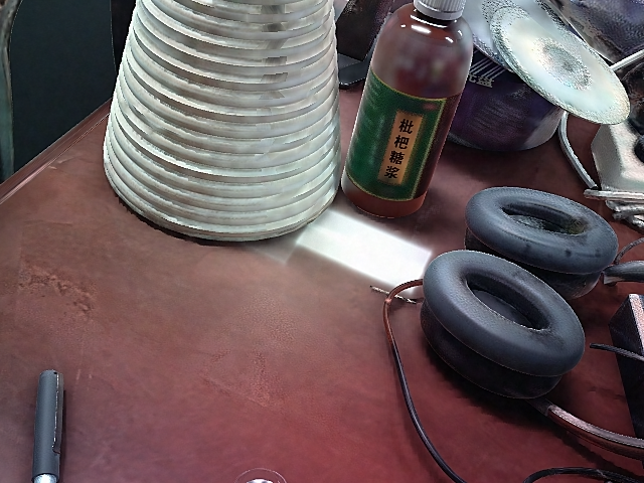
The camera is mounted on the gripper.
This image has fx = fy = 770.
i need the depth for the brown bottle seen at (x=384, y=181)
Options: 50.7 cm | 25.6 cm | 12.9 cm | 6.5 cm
50.7 cm
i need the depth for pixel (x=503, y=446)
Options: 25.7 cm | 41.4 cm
41.4 cm
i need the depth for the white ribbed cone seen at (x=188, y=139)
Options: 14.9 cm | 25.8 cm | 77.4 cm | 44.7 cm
44.7 cm
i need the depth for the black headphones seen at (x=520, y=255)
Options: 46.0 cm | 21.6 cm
46.0 cm
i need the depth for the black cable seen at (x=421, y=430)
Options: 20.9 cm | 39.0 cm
39.0 cm
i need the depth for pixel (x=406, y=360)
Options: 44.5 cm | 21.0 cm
44.5 cm
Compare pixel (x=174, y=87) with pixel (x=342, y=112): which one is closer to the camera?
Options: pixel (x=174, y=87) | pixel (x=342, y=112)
pixel (x=174, y=87)
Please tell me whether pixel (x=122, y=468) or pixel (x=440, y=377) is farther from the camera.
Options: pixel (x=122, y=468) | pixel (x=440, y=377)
pixel (x=440, y=377)
